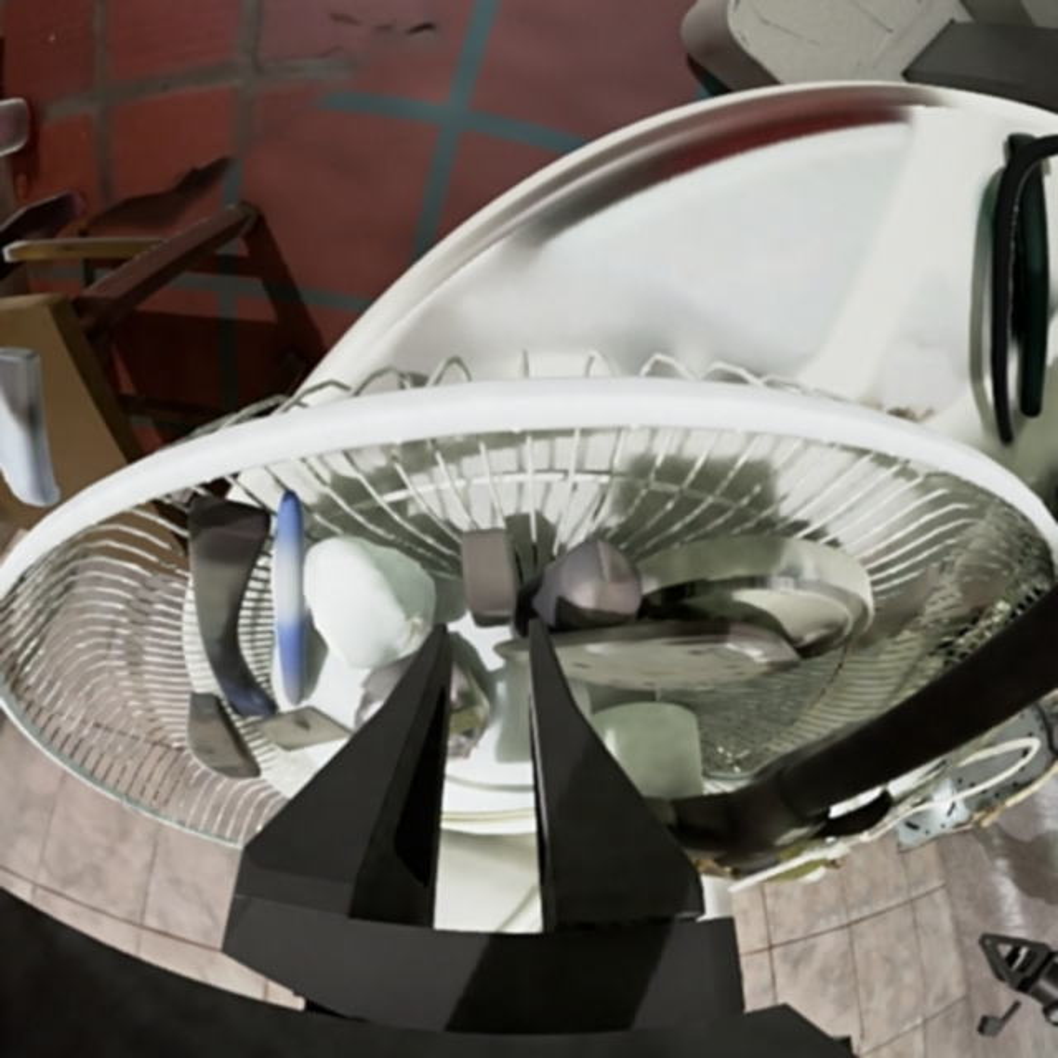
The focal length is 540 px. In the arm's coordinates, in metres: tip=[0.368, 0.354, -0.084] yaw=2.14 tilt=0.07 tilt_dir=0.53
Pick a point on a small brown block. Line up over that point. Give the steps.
Small brown block: at (483, 579)
Spot straight below the gripper: (490, 613)
Error right in the image ~ -0.002 m
Error up in the image ~ 0.007 m
Image right, in the arm's axes = (cos(yaw), sin(yaw)) = (cos(2.14), sin(2.14)) = (-0.539, 0.842)
Image up, in the arm's axes = (-sin(yaw), cos(yaw)) = (-0.842, -0.539)
Move = error right * image right + error up * image up = -0.002 * (-0.539, 0.842) + 0.007 * (-0.842, -0.539) = (-0.005, -0.005) m
New position = tip + move = (0.368, 0.354) + (-0.005, -0.005) = (0.363, 0.349) m
Length of the move = sqrt((-0.005)**2 + (-0.005)**2) = 0.007 m
Lined up before moving (within 0.02 m)? 0.007 < 0.02, so yes
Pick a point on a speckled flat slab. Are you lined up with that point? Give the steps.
Speckled flat slab: at (614, 660)
Spot straight below the gripper: (490, 613)
Error right in the image ~ 0.036 m
Error up in the image ~ -0.033 m
Image right, in the arm's axes = (cos(yaw), sin(yaw)) = (cos(2.14), sin(2.14)) = (-0.539, 0.842)
Image up, in the arm's axes = (-sin(yaw), cos(yaw)) = (-0.842, -0.539)
Move = error right * image right + error up * image up = 0.036 * (-0.539, 0.842) + (-0.033) * (-0.842, -0.539) = (0.008, 0.048) m
New position = tip + move = (0.368, 0.354) + (0.008, 0.048) = (0.376, 0.402) m
Length of the move = sqrt(0.008**2 + 0.048**2) = 0.049 m
Lined up (within 0.02 m)? 0.049 >= 0.02, so no
